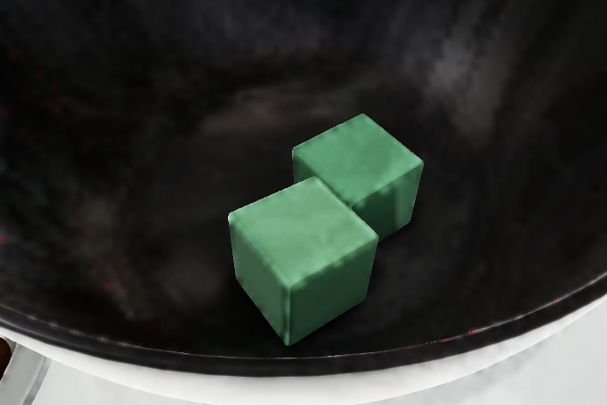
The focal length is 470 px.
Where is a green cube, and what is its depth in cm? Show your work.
Location: (375, 167)
Edges: (313, 137), (413, 206)
Apparent size = sqrt((413 - 313)**2 + (206 - 137)**2) = 121 px
True size ~ 3.4 cm
Distance = focal length * true size / apparent size = 470 * 3.4 / 121 = 13.2 cm
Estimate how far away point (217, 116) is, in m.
0.169
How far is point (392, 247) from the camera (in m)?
0.137
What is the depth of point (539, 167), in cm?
13.7
